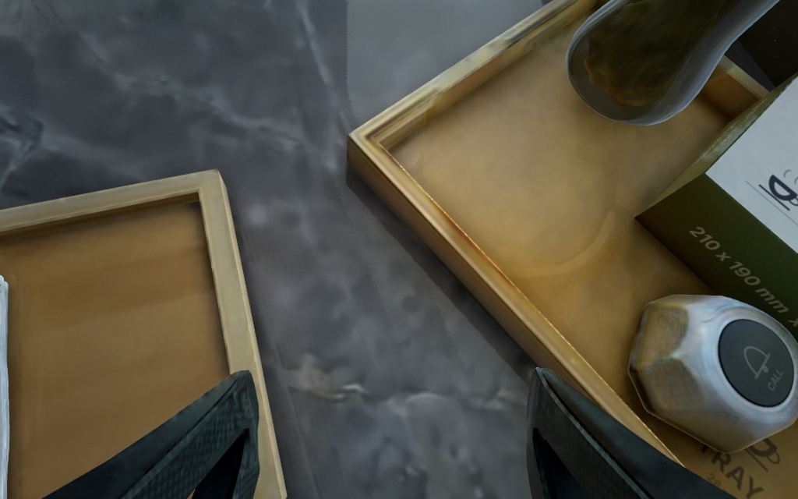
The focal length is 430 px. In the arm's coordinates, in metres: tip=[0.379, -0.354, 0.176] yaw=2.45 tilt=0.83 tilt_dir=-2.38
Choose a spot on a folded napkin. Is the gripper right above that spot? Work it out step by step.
Folded napkin: at (3, 341)
Spot straight below the gripper: (366, 402)
Gap right in the picture ≈ -0.136 m
Gap up in the picture ≈ 0.023 m
Picture right, in the arm's axes = (cos(yaw), sin(yaw)) = (cos(2.45), sin(2.45)) = (-0.770, 0.638)
Picture up, in the arm's axes = (-sin(yaw), cos(yaw)) = (-0.638, -0.770)
Move = gap right * picture right + gap up * picture up = -0.136 * (-0.770, 0.638) + 0.023 * (-0.638, -0.770) = (0.090, -0.104) m
Goal = tip + move = (0.379, -0.354) + (0.090, -0.104) = (0.469, -0.458) m
Length of the move = sqrt(0.090^2 + (-0.104)^2) = 0.138 m
Lined up (within 0.02 m)? 0.138 >= 0.02, so no
